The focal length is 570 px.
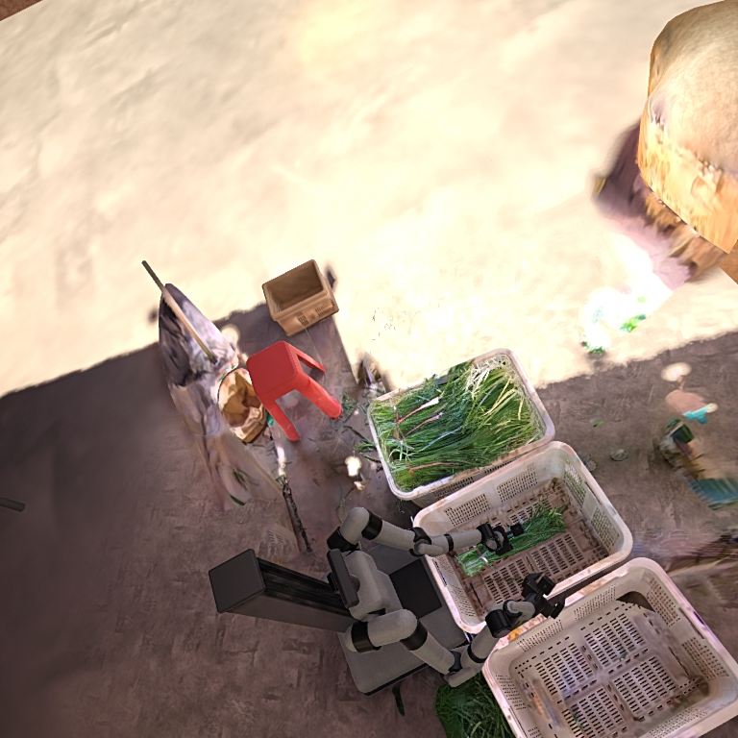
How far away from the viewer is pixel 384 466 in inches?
91.34

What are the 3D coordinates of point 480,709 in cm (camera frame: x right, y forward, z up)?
(41.1, 207.9, -125.2)

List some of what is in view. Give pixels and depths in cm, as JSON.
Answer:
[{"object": "white plastic crate", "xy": [428, 498], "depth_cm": 237.0}, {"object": "red plastic stool", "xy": [282, 364], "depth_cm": 264.2}, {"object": "small tan crate", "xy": [317, 300], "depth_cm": 309.5}]

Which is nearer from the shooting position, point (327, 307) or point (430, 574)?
point (430, 574)

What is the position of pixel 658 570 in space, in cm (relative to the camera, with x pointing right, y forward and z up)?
(95.4, 186.3, -66.3)

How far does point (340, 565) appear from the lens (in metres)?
1.721

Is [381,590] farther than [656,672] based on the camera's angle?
No

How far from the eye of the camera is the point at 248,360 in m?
2.714

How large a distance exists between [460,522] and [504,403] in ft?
1.850

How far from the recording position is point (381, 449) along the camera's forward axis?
7.747ft

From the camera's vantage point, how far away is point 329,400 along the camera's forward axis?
9.263 feet

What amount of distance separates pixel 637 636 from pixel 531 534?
0.503 m

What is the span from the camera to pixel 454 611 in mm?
2001

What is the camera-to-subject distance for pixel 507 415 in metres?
2.285

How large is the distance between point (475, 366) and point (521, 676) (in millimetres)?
1222

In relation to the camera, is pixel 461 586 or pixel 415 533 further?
pixel 461 586

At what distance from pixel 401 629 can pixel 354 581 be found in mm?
197

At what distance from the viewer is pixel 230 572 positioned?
139.0cm
